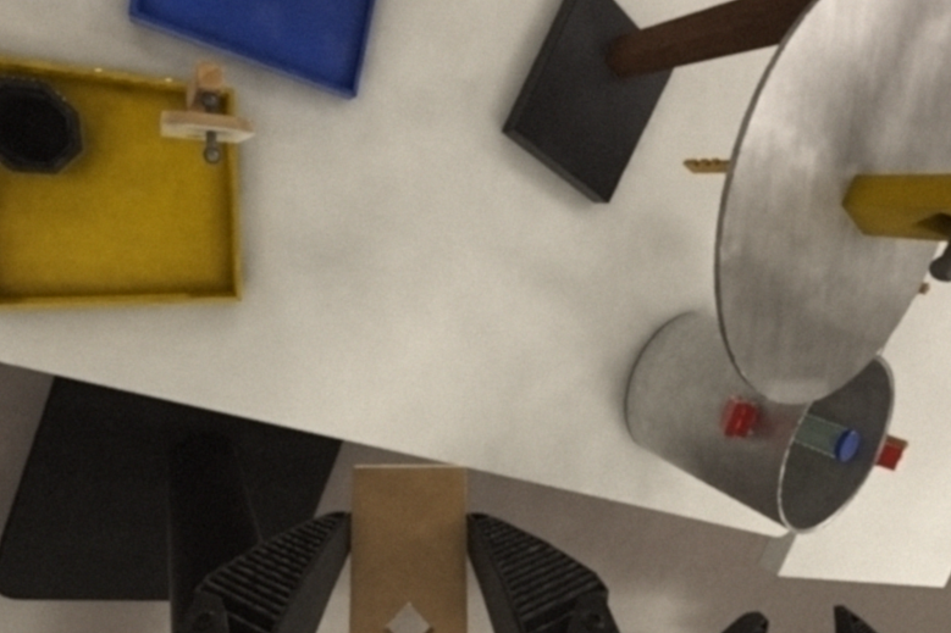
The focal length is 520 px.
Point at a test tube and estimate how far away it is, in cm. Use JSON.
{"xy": [844, 443], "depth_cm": 44.6}
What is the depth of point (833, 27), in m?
0.180
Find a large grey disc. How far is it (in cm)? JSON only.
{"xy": [807, 176], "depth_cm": 19.6}
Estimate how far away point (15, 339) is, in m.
0.278
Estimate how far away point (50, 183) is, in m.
0.262
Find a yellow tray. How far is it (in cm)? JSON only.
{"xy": [100, 222], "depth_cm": 27.5}
